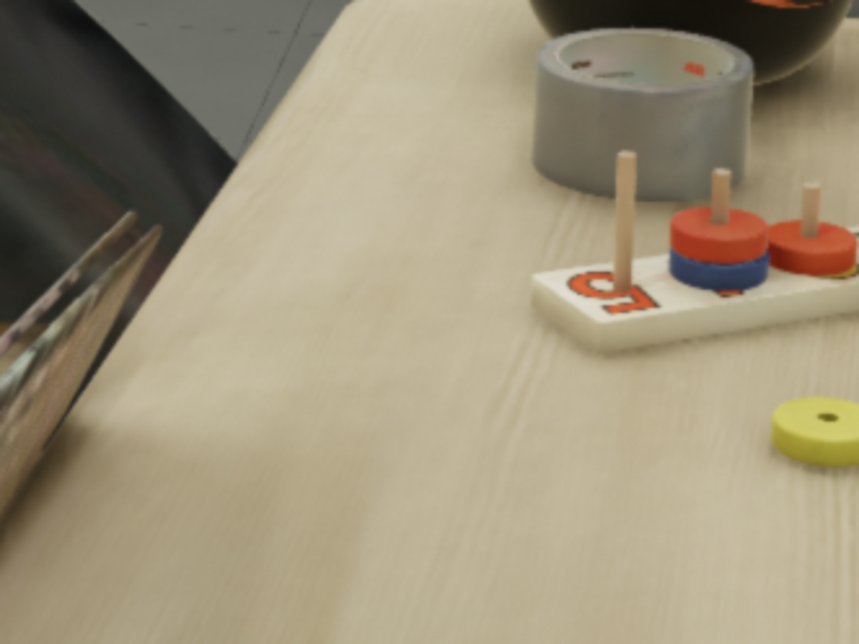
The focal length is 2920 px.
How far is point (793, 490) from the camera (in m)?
0.945
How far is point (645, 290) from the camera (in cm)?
107.5
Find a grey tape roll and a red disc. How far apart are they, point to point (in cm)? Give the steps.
Grey tape roll: at (702, 91), depth ≈ 120.2 cm
Red disc: at (813, 252), depth ≈ 109.6 cm
Offset in the image plane ≈ 7.1 cm
Depth offset = 120.2 − 109.6 = 10.6 cm
Total distance = √(offset in the image plane² + depth offset²) = √(7.1² + 10.6²) = 12.8 cm
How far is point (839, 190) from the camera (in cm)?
124.1
